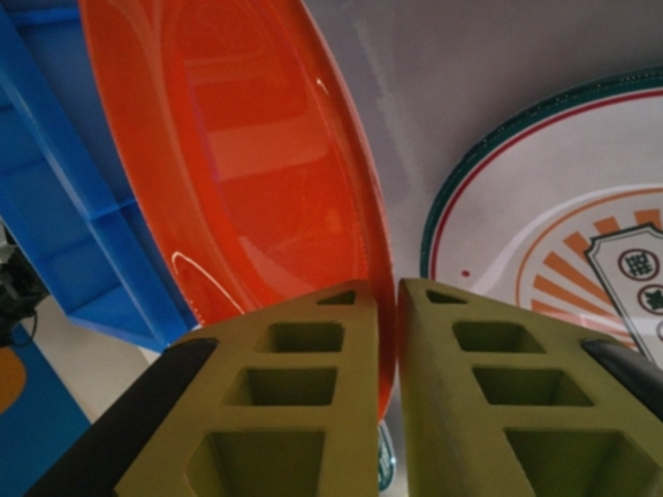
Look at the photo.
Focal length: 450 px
Between pixel (x=29, y=98) and pixel (x=530, y=193), the greater distance from the camera belongs to pixel (x=29, y=98).
The depth at pixel (x=50, y=310) is 88 centimetres.
Looking through the camera, pixel (x=347, y=178) is about 7 centimetres away.
